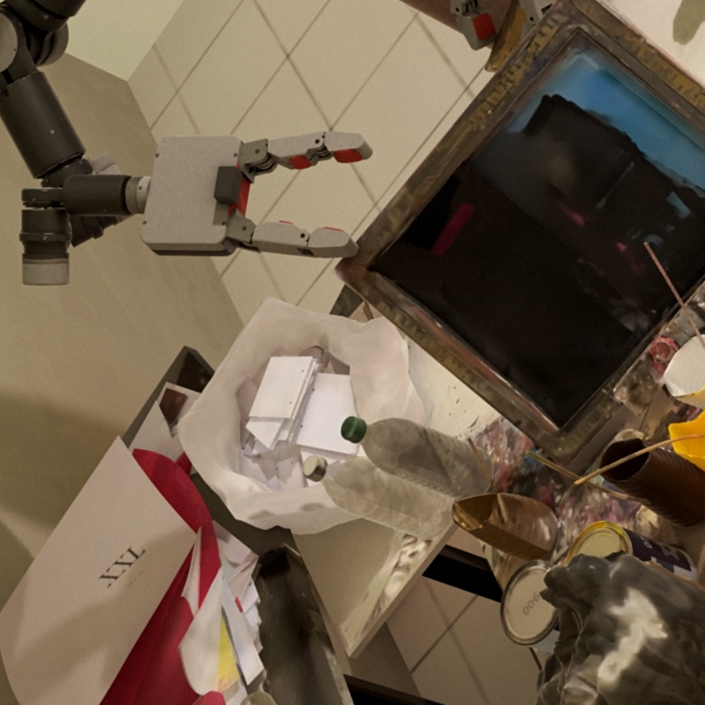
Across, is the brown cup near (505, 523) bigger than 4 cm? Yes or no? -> yes
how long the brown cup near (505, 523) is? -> 12 cm
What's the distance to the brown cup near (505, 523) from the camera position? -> 264 cm
